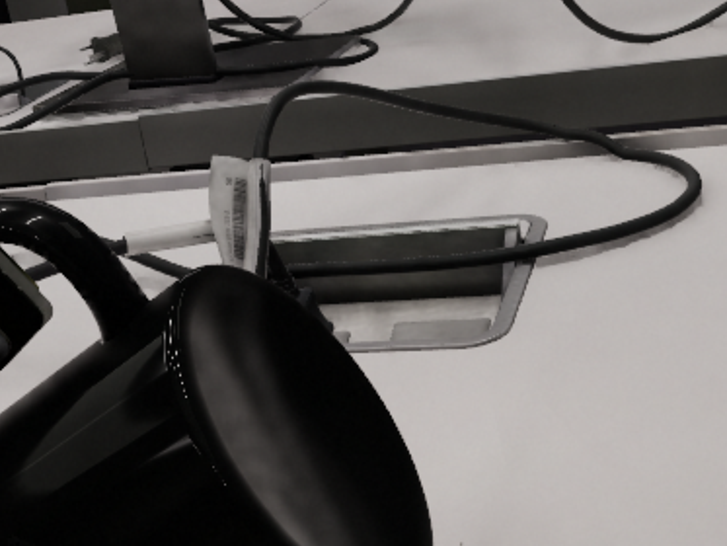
How far is the spot at pixel (x=102, y=84) from the cup near (x=158, y=523)? In meters, please.
0.901
Is the cup near (x=158, y=523) at less than 0.3 m from the camera?
yes
Estimate depth: the spot at pixel (x=390, y=94). In meters, please.
0.712
What is the distance between the spot at pixel (x=149, y=474) and the spot at pixel (x=301, y=141), measured point to point? In meters, please.
0.733
How far does the camera sit from the spot at pixel (x=301, y=141)? In meters, please.
0.964
